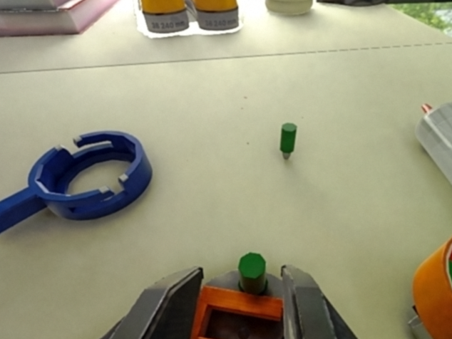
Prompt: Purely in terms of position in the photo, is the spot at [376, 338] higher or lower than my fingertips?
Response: Lower

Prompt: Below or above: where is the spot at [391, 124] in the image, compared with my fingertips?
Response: Above

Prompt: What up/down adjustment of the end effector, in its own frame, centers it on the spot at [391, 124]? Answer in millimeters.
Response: 51 millimeters up

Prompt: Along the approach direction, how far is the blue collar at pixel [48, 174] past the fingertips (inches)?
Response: 3.3 inches

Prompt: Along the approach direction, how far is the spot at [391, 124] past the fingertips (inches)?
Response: 6.2 inches

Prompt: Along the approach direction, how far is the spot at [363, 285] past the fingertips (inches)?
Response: 1.2 inches

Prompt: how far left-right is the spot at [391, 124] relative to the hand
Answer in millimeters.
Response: 130 millimeters to the right

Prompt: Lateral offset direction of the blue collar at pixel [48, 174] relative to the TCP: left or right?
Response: Left

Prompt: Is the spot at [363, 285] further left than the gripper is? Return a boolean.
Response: False

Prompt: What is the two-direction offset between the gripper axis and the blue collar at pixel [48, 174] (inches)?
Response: 5.3 inches to the left and 0.8 inches up

